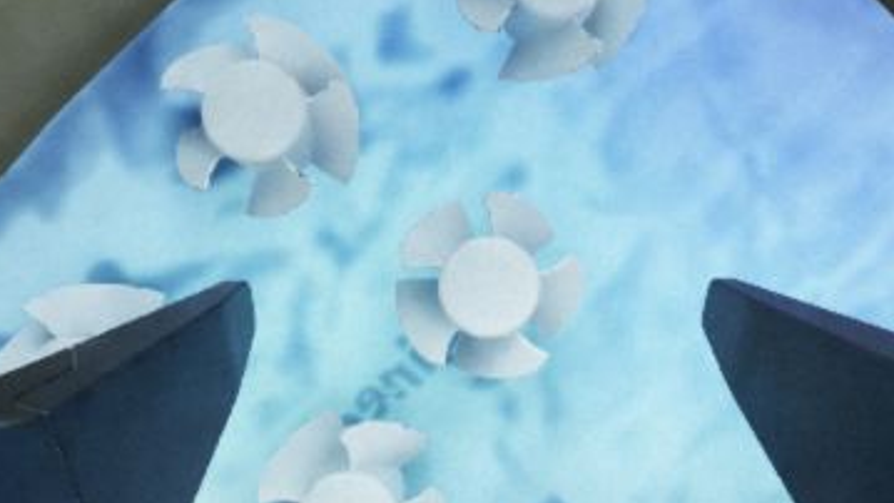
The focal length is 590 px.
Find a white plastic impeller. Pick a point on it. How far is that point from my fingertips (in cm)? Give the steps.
Where the fingertips would meet: pixel (483, 306), depth ≈ 11.2 cm
White plastic impeller: pixel (504, 297), depth ≈ 13.5 cm
Forward = object depth − fingertip depth = 13.5 − 11.2 = 2.3 cm
Right of the fingertips ≈ 0.6 cm
Down from the fingertips ≈ -0.1 cm
Total distance = √(forward² + right² + down²) = √(2.3² + 0.6² + (-0.1)²) = 2.4 cm
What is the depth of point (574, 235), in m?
0.161
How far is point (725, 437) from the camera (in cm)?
16.5
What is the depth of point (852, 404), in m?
0.078
